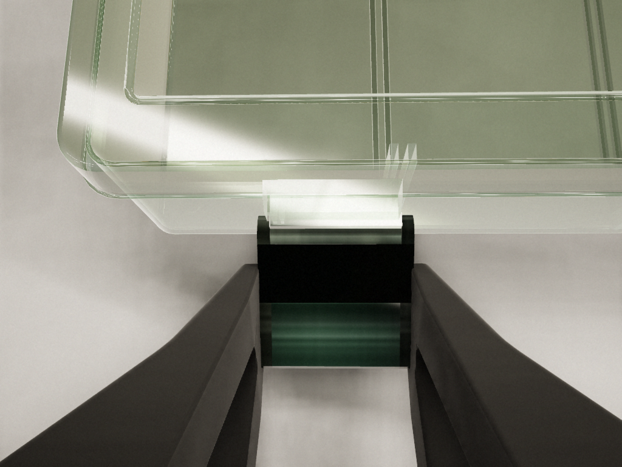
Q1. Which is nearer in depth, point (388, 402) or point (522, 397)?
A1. point (522, 397)

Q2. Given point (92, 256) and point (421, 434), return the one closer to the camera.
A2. point (421, 434)

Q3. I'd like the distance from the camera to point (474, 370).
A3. about 73 mm

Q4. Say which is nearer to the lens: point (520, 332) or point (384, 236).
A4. point (384, 236)

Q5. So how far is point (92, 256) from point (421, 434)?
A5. about 79 mm

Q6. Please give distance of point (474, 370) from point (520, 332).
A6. about 65 mm

